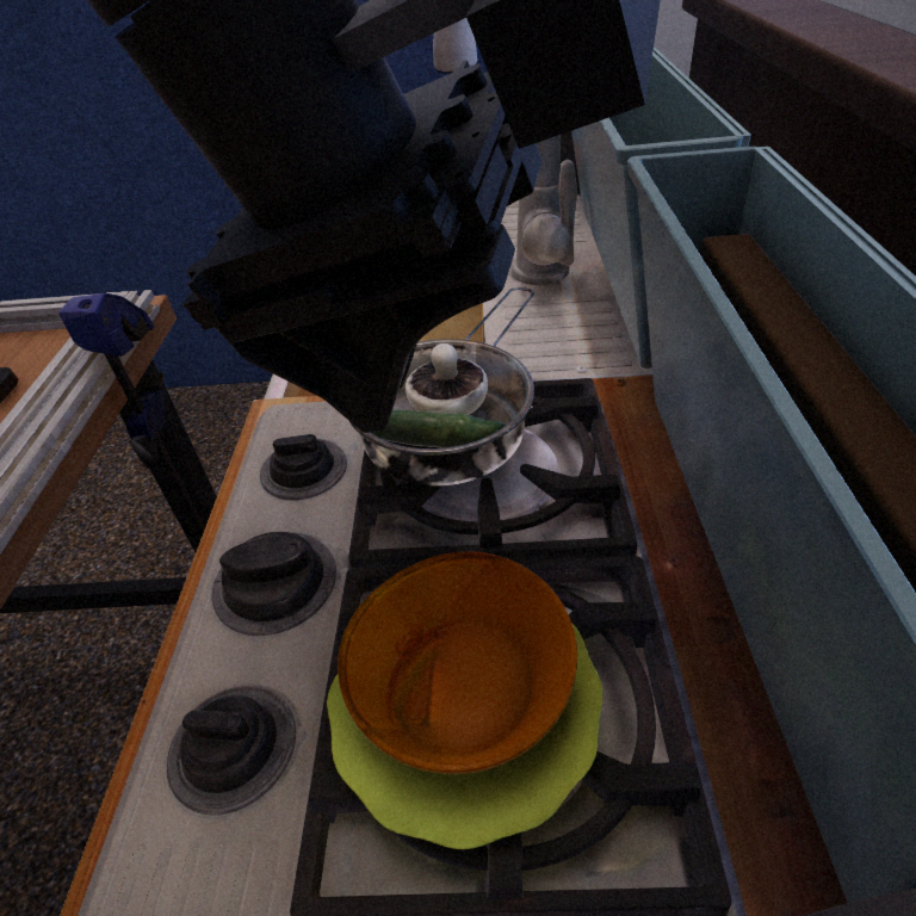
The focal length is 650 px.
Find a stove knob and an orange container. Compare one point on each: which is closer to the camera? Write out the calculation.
Stove knob: pixel (284, 573), depth ≈ 29.4 cm
Orange container: pixel (491, 691), depth ≈ 23.1 cm
Comparison: 23.1 < 29.4
Closer to the camera: orange container
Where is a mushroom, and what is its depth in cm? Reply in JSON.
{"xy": [432, 388], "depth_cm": 34.1}
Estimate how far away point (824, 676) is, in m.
0.153
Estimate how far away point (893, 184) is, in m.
0.400
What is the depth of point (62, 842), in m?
0.740
